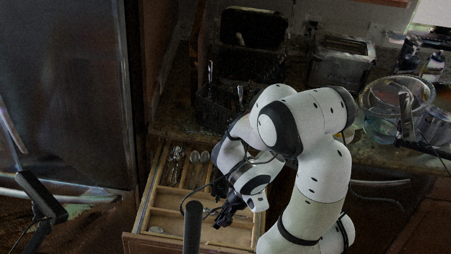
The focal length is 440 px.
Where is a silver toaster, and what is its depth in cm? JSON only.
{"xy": [329, 51], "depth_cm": 182.6}
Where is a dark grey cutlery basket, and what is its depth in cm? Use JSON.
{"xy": [204, 124], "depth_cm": 170.7}
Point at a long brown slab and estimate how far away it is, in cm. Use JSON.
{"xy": [201, 19], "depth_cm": 167.2}
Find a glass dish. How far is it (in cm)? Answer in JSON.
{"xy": [381, 102], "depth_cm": 168.7}
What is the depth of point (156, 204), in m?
1.574
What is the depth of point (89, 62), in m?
1.314
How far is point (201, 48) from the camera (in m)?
1.748
